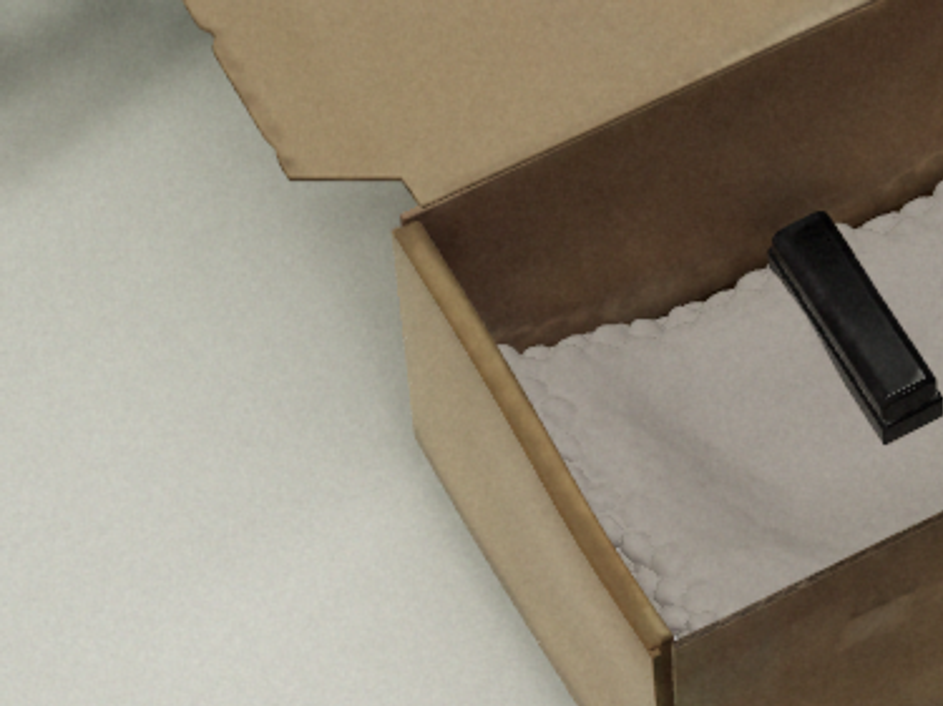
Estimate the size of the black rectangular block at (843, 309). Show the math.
Physical size ≈ 6.9 cm
Edge pixels: (788, 226), (920, 427)
Size in pixels = √((920 - 788)² + (427 - 226)²) = 240 px
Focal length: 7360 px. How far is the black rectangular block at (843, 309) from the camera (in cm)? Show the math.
Depth = focal length · physical size / size in pixels = 7360 · 6.9 / 240 = 211.6 cm
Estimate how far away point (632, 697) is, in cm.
199.1
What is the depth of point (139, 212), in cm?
214.4
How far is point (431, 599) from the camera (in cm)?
208.7
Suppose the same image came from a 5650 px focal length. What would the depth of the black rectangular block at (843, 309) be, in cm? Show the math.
Depth = focal length · physical size / size in pixels = 5650 · 6.9 / 240 = 162.4 cm
